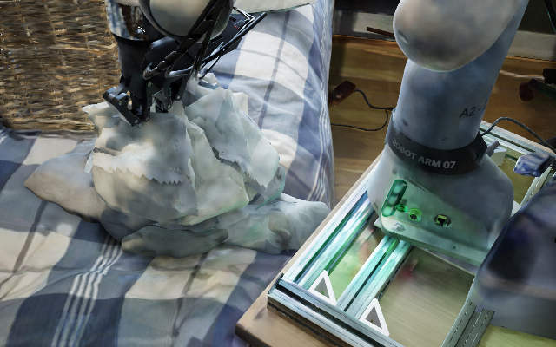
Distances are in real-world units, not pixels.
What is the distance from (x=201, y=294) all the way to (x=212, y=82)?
33.6cm

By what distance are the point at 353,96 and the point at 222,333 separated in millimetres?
1684

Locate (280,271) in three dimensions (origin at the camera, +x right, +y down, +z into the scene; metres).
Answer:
(0.003, 0.144, 0.975)

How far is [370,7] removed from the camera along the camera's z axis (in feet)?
8.632

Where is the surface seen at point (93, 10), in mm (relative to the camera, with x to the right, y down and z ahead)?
(-278, -246, 997)

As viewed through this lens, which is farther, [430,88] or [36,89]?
[36,89]

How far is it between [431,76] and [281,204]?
1.174 feet

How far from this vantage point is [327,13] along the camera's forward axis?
1789 mm

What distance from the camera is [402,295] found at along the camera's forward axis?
0.916 meters

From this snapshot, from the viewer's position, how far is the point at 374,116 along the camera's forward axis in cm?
237.7

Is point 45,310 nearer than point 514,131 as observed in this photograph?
Yes

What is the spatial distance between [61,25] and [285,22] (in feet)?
2.015

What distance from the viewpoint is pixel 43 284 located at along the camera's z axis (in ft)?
3.040

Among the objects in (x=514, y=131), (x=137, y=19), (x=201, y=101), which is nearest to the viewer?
(x=137, y=19)

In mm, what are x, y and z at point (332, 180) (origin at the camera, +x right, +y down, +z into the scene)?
(117, 14, 1421)

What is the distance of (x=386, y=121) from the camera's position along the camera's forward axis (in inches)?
92.48

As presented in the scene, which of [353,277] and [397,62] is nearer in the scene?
[353,277]

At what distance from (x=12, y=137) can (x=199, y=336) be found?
21.90 inches

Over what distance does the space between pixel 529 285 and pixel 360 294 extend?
8.36 inches

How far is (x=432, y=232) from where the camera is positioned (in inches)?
35.95

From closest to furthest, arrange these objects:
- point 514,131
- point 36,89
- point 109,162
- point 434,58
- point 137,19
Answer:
1. point 434,58
2. point 137,19
3. point 109,162
4. point 36,89
5. point 514,131

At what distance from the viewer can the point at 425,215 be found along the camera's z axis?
2.955 feet

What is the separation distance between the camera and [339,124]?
7.623 ft
